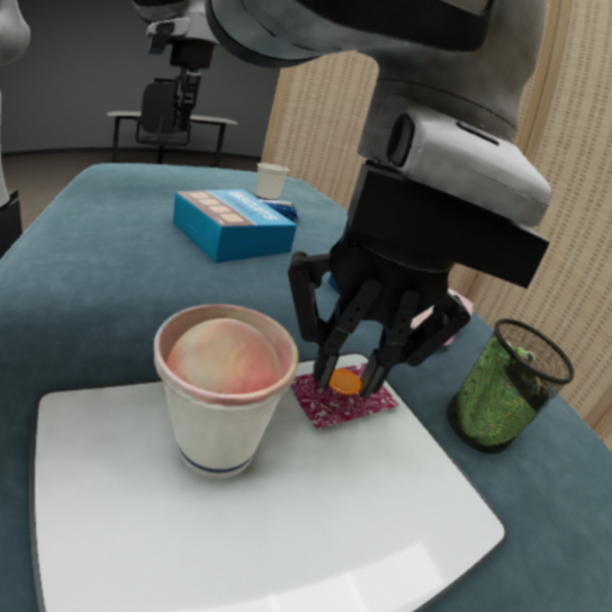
- dist the blue cookie box at pixel column 250, row 231 to the white paper cup at pixel column 218, row 453 (millimeters): 345
- straight-line distance point column 581, row 230 to point column 441, row 300 (millimeters): 629
- measured depth of the black mesh pen holder at pixel column 545, row 376 (millimeters): 216
- extra depth of point column 477, row 487 over the white paper cup at pixel column 218, row 453 (millimeters): 60
- depth of point column 581, row 230 (millimeters): 570
- point column 537, row 18 depth from viewpoint (millimeters): 106
